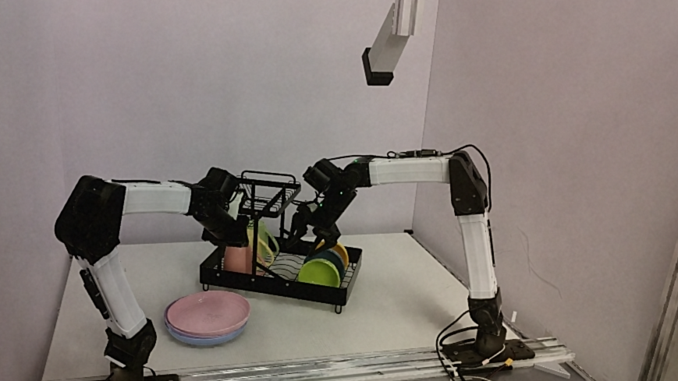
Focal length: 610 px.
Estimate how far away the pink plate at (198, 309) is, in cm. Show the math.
True size ≈ 19.9 cm
Edges: (166, 313), (250, 313)
Apparent size = 250 − 166 = 84 px
Distance = focal length × true size ÷ apparent size = 610 × 19.9 ÷ 84 = 144.5 cm
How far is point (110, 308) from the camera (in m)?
1.114
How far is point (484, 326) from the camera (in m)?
1.353
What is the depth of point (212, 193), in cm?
122.3
